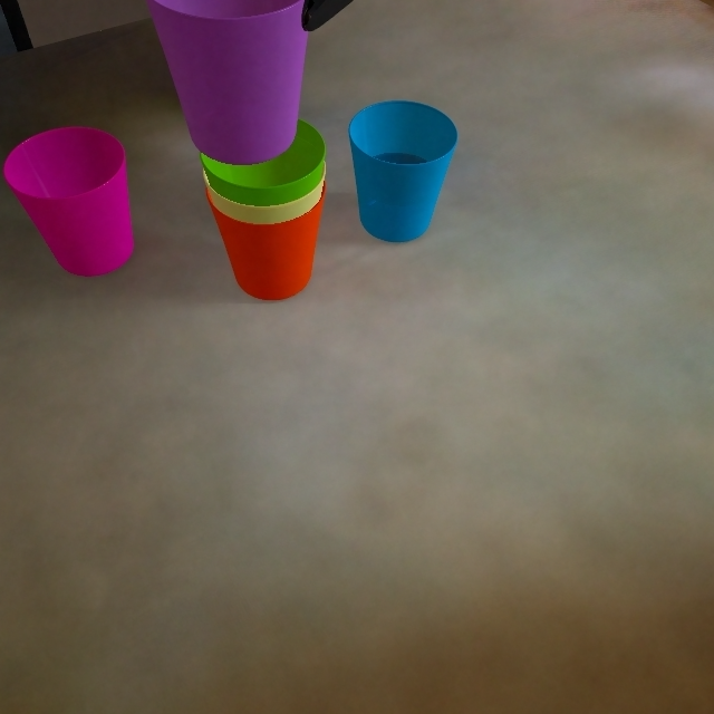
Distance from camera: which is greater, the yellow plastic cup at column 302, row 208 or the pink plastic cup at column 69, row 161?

The pink plastic cup.

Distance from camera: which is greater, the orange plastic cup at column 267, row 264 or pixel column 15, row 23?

Pixel column 15, row 23.

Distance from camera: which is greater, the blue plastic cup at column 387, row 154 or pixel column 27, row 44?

Pixel column 27, row 44.

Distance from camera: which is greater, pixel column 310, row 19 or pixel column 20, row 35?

Pixel column 20, row 35.

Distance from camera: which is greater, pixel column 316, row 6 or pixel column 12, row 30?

Pixel column 12, row 30.

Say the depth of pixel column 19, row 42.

834 mm.

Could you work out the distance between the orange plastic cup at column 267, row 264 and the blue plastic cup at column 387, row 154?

154 mm.

